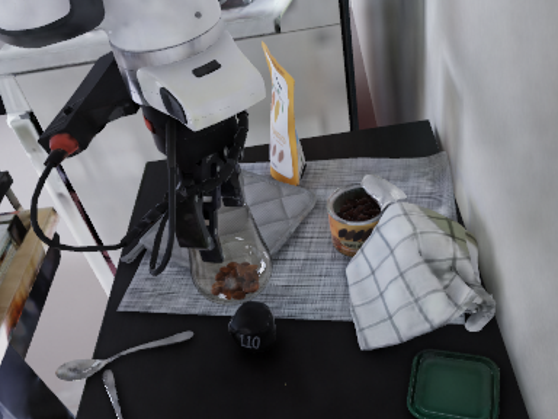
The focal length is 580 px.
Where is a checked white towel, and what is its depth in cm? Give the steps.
Location: (387, 280)
Edges: (349, 282), (477, 259)
Size in the image = sqrt((477 - 349)^2 + (282 - 259)^2) = 130 px
Physical size: about 15.7 cm
Distance = focal length * physical size / size in the image = 580 * 15.7 / 130 = 70.0 cm
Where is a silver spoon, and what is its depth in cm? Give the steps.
Location: (79, 367)
Edges: (57, 376), (191, 331)
Size in the image = sqrt((191 - 57)^2 + (376 - 331)^2) = 141 px
Physical size: about 17.3 cm
Distance = focal length * physical size / size in the image = 580 * 17.3 / 141 = 71.2 cm
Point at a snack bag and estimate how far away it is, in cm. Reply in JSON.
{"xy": [288, 156], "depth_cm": 87.7}
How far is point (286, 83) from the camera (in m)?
0.783
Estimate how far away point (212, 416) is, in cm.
64.8
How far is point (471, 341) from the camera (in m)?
0.657
